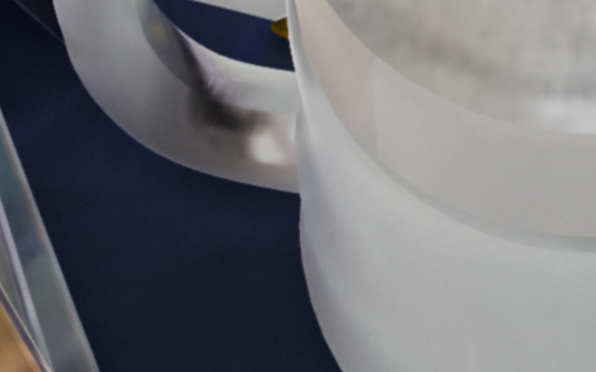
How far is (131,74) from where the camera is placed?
0.44 meters

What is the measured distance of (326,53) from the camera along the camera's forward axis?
13.56 inches

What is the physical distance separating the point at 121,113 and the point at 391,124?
117mm

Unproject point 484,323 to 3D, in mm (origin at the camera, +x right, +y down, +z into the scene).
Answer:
(23, 17, 387)

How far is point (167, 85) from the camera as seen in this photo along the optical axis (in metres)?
0.46

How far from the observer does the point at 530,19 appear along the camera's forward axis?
332 millimetres

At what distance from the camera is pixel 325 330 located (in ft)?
1.49

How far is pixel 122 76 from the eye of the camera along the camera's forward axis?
17.31 inches

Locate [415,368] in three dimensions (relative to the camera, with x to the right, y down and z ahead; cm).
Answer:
(1.6, 2.5, 41.7)

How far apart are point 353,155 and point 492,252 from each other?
0.79 inches

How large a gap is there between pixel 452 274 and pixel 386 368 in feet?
0.19

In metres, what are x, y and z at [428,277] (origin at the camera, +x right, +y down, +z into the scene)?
(0.016, 0.011, 0.381)

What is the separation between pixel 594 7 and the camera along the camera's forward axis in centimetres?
33.2

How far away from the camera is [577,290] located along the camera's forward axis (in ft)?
1.20

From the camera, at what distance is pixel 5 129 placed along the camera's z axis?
0.47 metres
